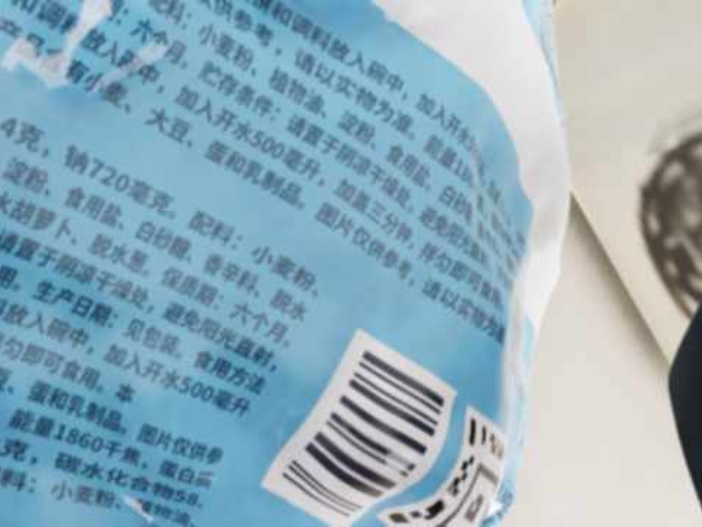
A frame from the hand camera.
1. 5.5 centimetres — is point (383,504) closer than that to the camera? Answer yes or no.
no
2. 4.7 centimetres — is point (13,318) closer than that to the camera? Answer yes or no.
no
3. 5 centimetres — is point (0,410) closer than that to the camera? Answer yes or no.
no
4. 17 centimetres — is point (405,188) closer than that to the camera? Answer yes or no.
yes
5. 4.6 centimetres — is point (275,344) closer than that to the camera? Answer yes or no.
no
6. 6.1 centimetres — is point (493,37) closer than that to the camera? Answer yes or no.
no
